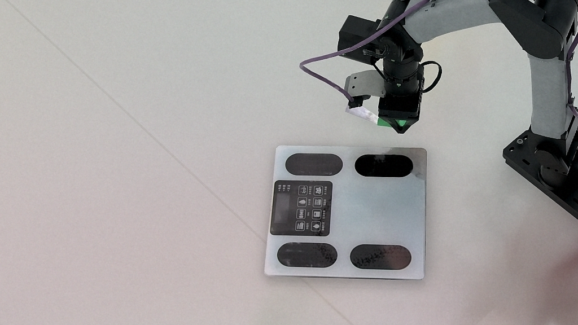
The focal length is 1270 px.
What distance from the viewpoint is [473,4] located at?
5.999 feet

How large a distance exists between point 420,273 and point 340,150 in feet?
0.908

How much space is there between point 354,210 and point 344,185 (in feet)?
0.178

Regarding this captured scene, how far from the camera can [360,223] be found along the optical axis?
2.111 metres

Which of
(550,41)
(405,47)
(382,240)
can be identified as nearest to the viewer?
(550,41)

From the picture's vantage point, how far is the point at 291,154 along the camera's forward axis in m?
2.201

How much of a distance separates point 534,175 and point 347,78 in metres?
0.351

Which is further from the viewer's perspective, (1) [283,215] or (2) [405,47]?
(1) [283,215]

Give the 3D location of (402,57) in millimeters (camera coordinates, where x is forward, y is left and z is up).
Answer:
(1982, -177, 163)

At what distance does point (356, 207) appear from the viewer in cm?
212.9

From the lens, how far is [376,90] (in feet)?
6.874

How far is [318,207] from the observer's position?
7.005 feet

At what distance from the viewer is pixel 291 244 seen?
2.098 metres

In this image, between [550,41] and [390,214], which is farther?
[390,214]

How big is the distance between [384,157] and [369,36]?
0.325 metres

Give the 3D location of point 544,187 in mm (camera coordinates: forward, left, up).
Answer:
(2098, -423, -41)

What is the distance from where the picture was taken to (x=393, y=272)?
2.053m

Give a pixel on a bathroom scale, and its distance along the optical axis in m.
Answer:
(377, 237), 2.093 m
